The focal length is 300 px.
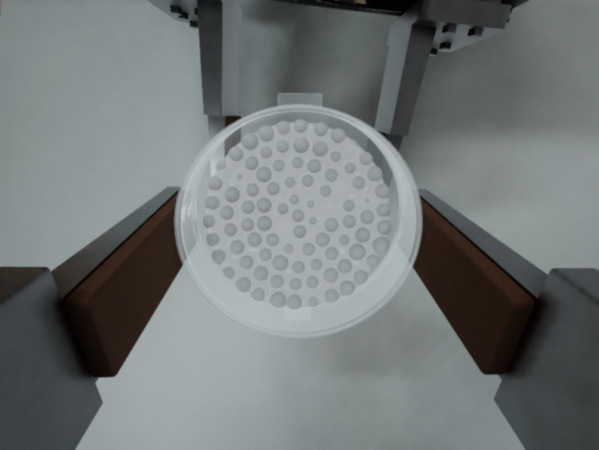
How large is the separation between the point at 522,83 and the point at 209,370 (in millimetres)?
223

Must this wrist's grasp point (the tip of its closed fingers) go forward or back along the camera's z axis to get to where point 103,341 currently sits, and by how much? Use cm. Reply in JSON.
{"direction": "back", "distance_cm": 4.2}

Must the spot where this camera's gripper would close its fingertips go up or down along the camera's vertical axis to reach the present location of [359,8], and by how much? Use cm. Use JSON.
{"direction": "up", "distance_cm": 7.7}

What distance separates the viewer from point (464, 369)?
0.529ft

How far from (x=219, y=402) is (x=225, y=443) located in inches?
0.87

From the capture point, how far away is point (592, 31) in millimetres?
159

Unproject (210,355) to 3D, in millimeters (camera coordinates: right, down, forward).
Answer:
(-47, 69, 158)

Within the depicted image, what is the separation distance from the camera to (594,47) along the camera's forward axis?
0.522 feet

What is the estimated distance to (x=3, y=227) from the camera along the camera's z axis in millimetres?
154

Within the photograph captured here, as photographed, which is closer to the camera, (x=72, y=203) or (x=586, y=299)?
(x=586, y=299)

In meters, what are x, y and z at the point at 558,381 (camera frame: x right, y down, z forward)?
(0.032, 0.020, 0.038)

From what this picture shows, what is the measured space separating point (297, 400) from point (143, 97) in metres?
0.177

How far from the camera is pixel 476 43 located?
0.517 ft

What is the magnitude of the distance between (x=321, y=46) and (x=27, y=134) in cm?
15.7

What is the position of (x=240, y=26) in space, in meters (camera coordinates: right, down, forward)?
(-0.023, -0.078, 0.118)

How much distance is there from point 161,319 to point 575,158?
0.771ft

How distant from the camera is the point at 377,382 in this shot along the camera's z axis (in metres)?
0.160

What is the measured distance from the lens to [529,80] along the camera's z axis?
0.521ft

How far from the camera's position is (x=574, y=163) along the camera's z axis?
16.0 cm

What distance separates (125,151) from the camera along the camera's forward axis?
154mm

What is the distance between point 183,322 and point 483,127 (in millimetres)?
188

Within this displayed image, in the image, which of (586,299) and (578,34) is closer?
(586,299)

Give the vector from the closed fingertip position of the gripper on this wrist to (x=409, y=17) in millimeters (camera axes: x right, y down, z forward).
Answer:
(36, -63, 10)

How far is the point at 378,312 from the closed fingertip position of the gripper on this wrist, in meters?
0.098
